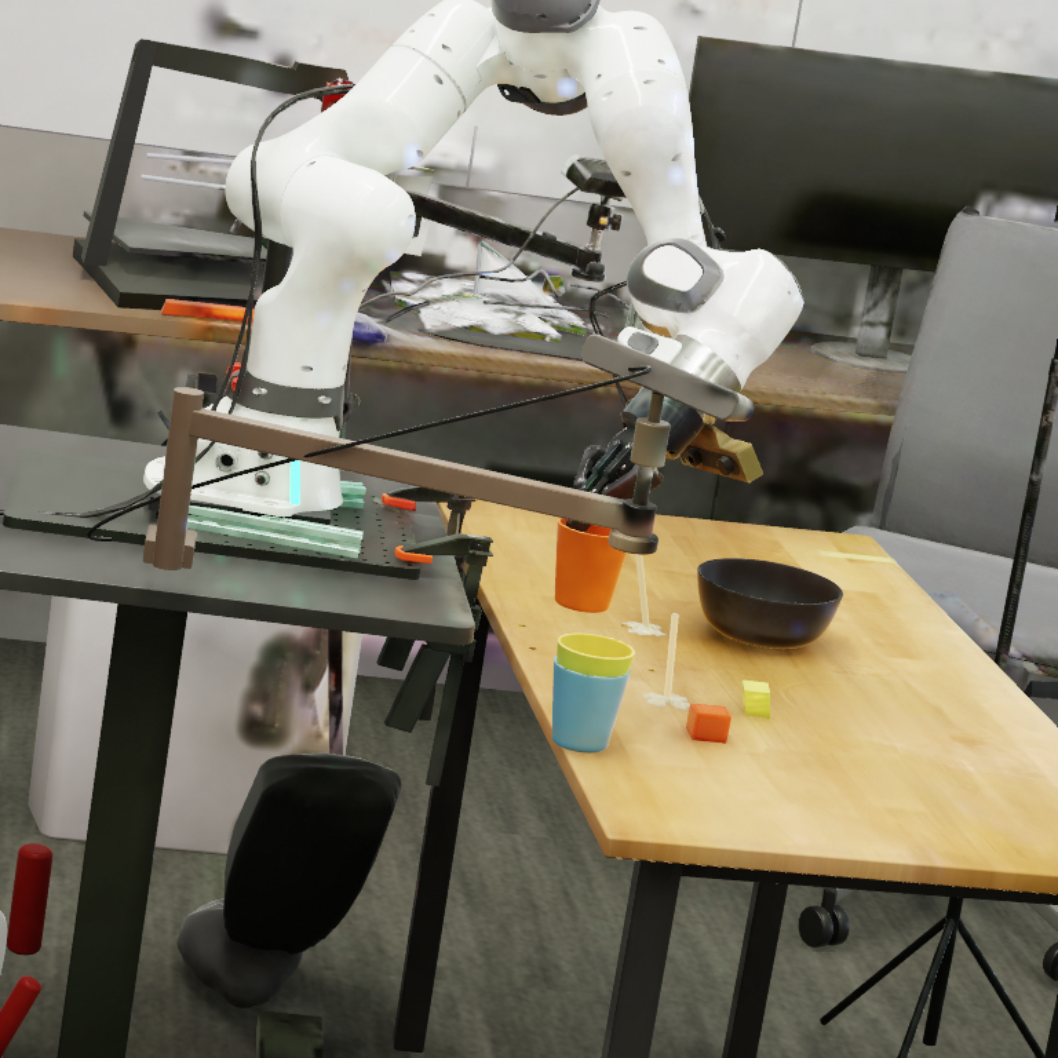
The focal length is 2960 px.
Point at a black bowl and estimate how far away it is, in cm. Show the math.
Pixel: (765, 599)
Endpoints: (698, 593), (834, 615)
Span in pixels = √((834 - 698)² + (615 - 593)²) = 138 px
Physical span ≈ 15.6 cm
Distance = focal length × physical span / span in pixels = 2960 × 15.6 / 138 = 334.6 cm
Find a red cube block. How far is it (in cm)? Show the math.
Pixel: (701, 715)
Endpoints: (687, 720), (730, 725)
Span in pixels = √((730 - 687)² + (725 - 720)²) = 43 px
Physical span ≈ 4.5 cm
Distance = focal length × physical span / span in pixels = 2960 × 4.5 / 43 = 309.8 cm
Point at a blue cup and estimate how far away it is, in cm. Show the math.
Pixel: (583, 718)
Endpoints: (552, 701), (618, 712)
Span in pixels = √((618 - 552)² + (712 - 701)²) = 67 px
Physical span ≈ 6.5 cm
Distance = focal length × physical span / span in pixels = 2960 × 6.5 / 67 = 287.2 cm
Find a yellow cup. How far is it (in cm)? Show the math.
Pixel: (599, 648)
Endpoints: (556, 649), (632, 661)
Span in pixels = √((632 - 556)² + (661 - 649)²) = 77 px
Physical span ≈ 7.5 cm
Distance = focal length × physical span / span in pixels = 2960 × 7.5 / 77 = 288.3 cm
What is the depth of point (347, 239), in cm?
316.5
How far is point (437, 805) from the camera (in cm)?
385.7
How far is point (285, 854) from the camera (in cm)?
383.5
